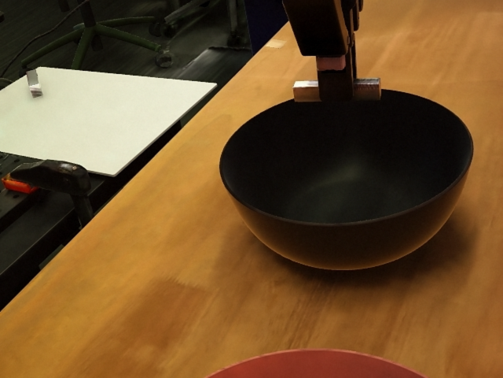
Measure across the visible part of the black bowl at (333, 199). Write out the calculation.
True size: about 16.5 cm
Edges: (228, 194), (469, 168)
Apparent size = sqrt((469 - 228)^2 + (194 - 168)^2) = 242 px
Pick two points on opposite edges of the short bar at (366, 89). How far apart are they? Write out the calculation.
True size: about 1.7 cm
Edges: (353, 89), (381, 89)
Apparent size = 381 - 353 = 28 px
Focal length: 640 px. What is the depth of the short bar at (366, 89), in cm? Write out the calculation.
Depth = focal length * true size / apparent size = 640 * 1.7 / 28 = 38.9 cm
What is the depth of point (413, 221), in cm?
37.4
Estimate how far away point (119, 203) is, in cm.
54.0
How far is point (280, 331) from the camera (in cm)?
39.6
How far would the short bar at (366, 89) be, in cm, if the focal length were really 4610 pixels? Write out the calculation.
Depth = focal length * true size / apparent size = 4610 * 1.7 / 28 = 279.9 cm
